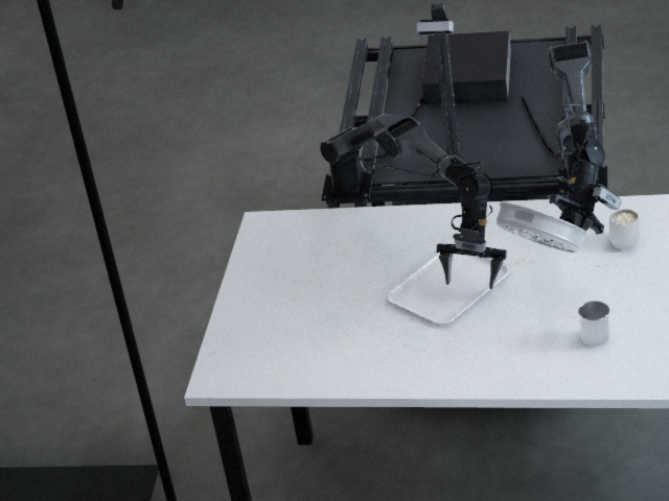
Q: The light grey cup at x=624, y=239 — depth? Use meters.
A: 4.33 m or so.
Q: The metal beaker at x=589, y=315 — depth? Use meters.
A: 4.12 m or so.
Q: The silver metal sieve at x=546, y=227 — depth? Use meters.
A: 3.98 m or so.
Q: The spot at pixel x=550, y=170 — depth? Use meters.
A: 4.70 m or so.
